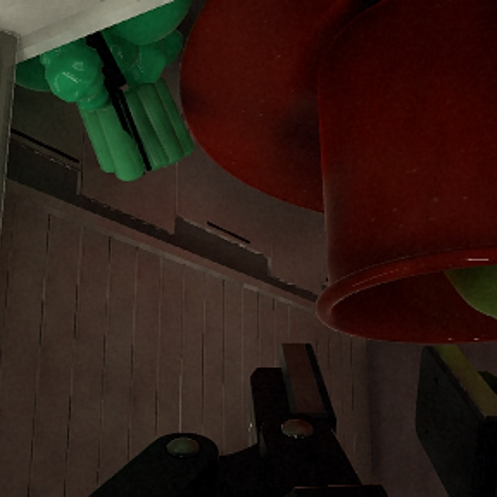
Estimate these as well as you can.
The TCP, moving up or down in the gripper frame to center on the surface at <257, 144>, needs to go 4 cm up.
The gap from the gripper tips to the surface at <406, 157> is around 6 cm.
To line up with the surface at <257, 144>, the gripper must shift left.
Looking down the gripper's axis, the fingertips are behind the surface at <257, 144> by 11 cm.
